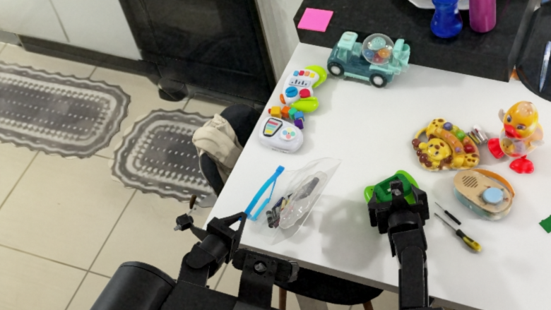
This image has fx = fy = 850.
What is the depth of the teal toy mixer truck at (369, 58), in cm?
217.9
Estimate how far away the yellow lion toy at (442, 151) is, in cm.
206.9
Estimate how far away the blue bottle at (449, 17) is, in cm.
215.5
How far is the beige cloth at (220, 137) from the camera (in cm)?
215.8
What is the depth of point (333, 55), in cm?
211.3
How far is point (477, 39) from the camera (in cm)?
206.0
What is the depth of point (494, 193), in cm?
184.8
